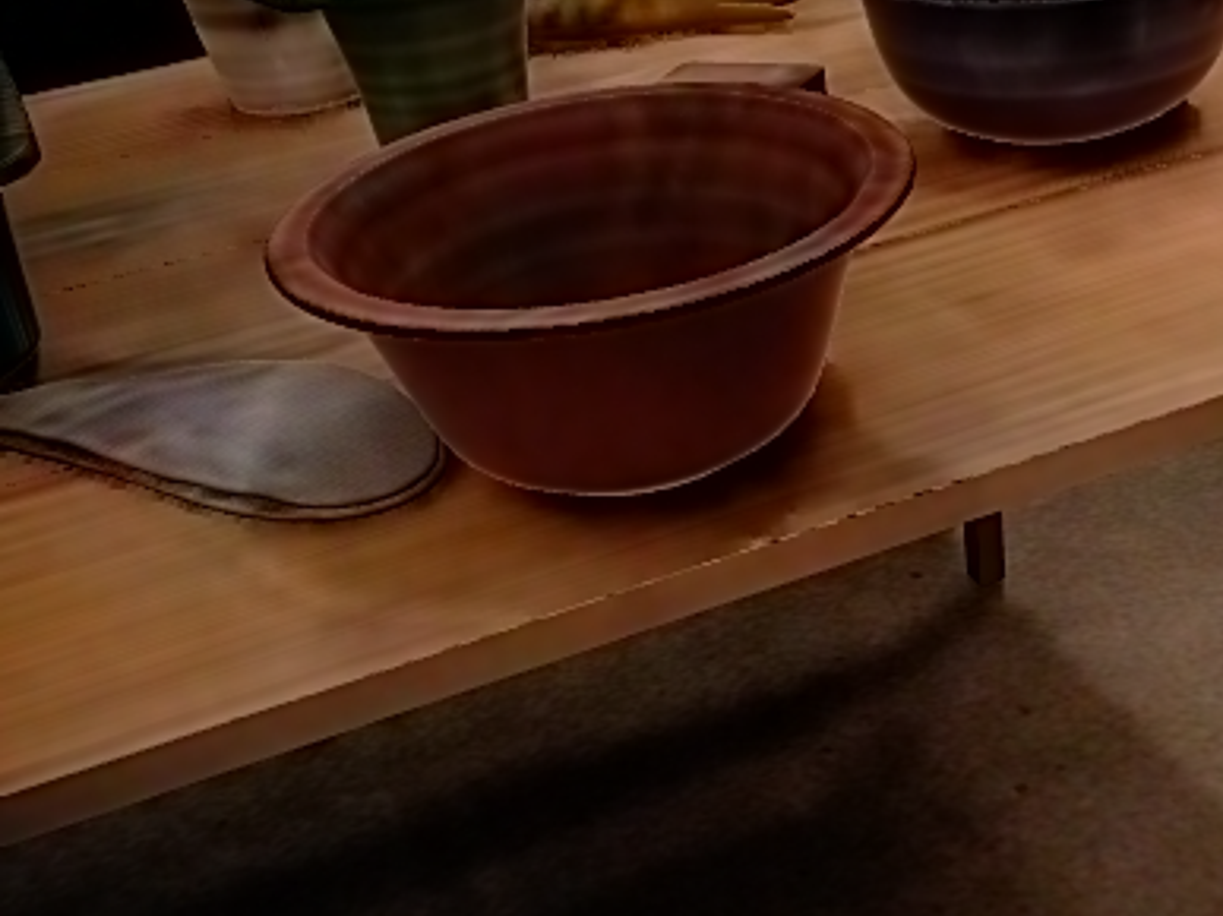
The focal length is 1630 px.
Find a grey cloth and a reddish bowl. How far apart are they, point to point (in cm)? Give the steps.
Grey cloth: at (257, 450), depth: about 44.8 cm
Reddish bowl: at (693, 289), depth: about 35.3 cm
Offset across the image: about 13.1 cm
Depth offset = 44.8 - 35.3 = 9.5 cm
Total distance = sqrt(offset across the image^2 + depth offset^2) = sqrt(13.1^2 + 9.5^2) = 16.2 cm
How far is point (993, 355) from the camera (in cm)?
46.8
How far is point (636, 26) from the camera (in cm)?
78.5
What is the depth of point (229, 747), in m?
0.36
